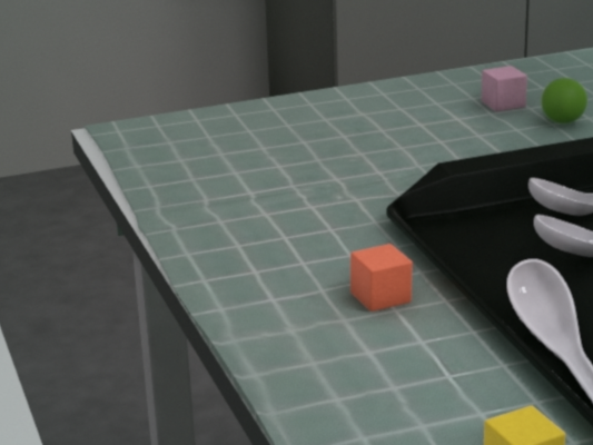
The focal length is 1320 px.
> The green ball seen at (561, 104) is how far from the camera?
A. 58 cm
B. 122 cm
B
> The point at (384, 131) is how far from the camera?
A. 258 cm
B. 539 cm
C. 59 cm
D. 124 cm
D
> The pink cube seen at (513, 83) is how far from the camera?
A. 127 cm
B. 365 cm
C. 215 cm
A
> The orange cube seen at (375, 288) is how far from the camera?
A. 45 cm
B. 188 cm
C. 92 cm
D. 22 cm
C
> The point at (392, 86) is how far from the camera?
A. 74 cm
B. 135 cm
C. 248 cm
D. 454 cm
B
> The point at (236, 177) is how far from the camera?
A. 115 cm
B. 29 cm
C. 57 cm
A
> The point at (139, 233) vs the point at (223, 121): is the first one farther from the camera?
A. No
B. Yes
A
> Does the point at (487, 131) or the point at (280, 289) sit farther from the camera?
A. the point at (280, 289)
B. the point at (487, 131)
B
